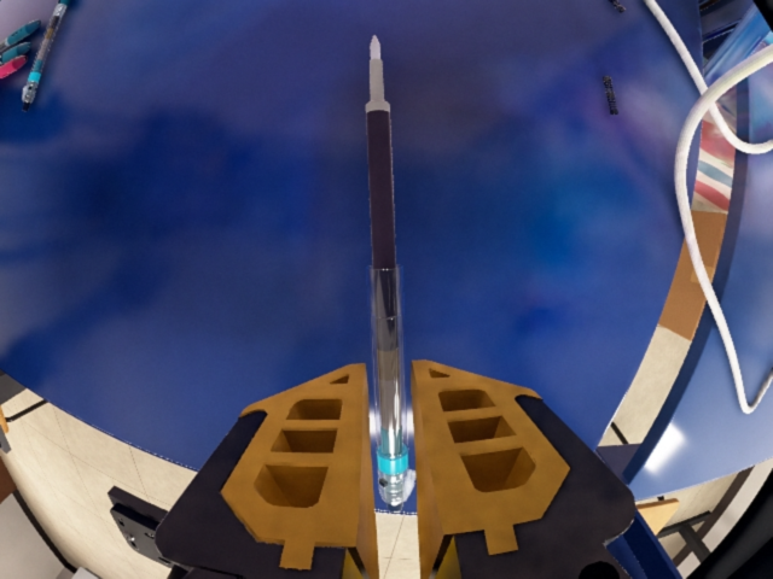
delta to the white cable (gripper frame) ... Right: 137 mm, up: 81 mm and forward: 46 mm.
